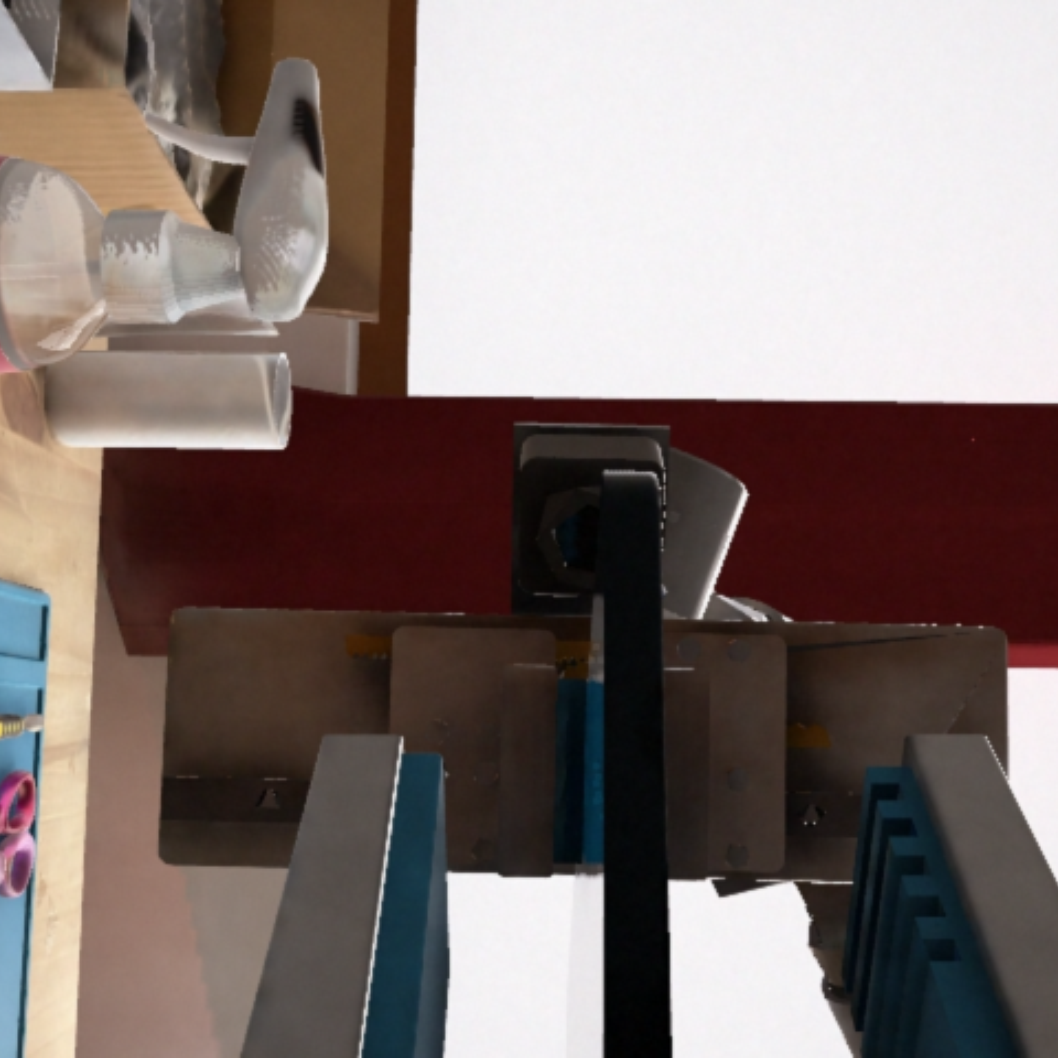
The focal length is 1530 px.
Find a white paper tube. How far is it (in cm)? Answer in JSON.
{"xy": [159, 395], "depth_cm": 71.3}
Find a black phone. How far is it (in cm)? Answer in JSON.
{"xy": [627, 585], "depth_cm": 12.4}
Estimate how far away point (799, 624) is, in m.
0.261
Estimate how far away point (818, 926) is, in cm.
69.7
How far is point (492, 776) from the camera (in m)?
0.243
